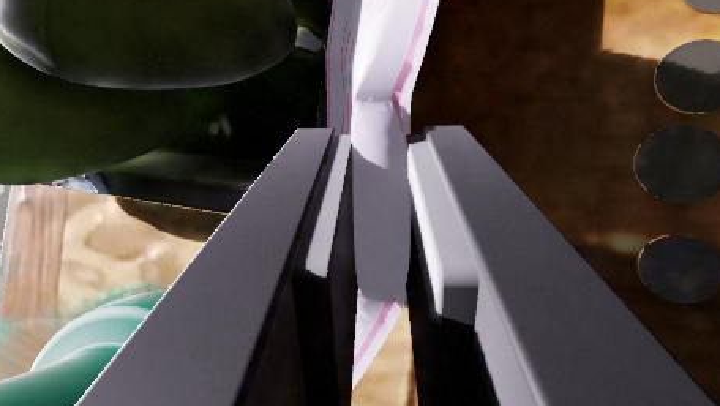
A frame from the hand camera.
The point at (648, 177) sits 133 mm from the camera.
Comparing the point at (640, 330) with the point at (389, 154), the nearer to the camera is the point at (640, 330).
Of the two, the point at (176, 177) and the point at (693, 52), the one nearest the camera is the point at (693, 52).
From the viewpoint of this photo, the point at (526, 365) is 21 mm away.
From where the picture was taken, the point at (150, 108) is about 161 mm away.
